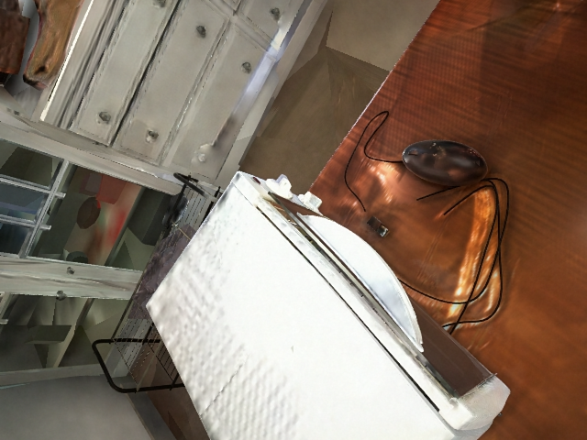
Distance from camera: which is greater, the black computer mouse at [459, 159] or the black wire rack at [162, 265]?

The black wire rack.

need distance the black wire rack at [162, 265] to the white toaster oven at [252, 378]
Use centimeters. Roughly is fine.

About 121 centimeters.

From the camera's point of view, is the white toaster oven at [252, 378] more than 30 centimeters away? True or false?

True.

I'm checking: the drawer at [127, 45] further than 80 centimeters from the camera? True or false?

True.

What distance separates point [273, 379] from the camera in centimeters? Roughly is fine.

About 39 centimeters.

